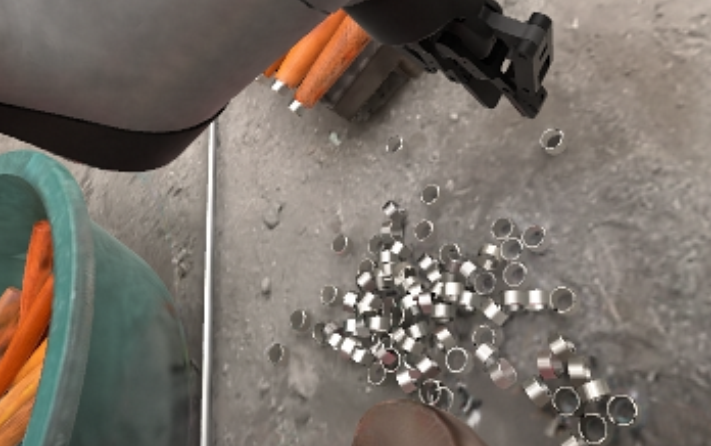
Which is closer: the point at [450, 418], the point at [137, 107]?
The point at [137, 107]

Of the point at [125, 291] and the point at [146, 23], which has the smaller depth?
The point at [146, 23]

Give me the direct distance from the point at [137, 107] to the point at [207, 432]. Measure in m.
Approx. 0.46 meters

